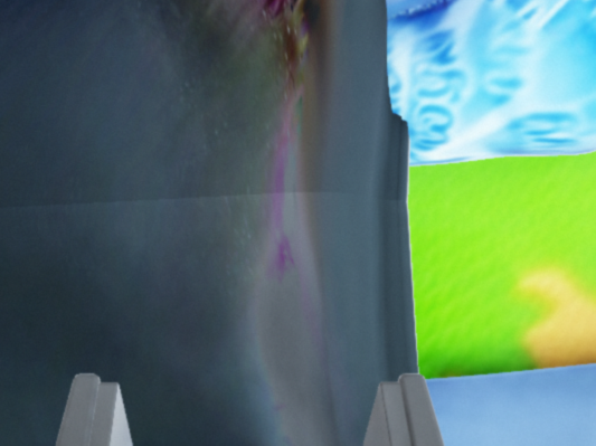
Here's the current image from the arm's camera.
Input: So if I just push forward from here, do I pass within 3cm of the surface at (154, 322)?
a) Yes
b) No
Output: b) No
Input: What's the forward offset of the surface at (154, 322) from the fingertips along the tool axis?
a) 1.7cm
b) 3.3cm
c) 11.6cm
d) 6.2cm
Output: d) 6.2cm
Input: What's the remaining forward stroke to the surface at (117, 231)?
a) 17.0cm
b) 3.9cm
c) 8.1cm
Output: c) 8.1cm
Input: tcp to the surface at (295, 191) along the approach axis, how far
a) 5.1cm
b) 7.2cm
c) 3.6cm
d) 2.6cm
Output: b) 7.2cm
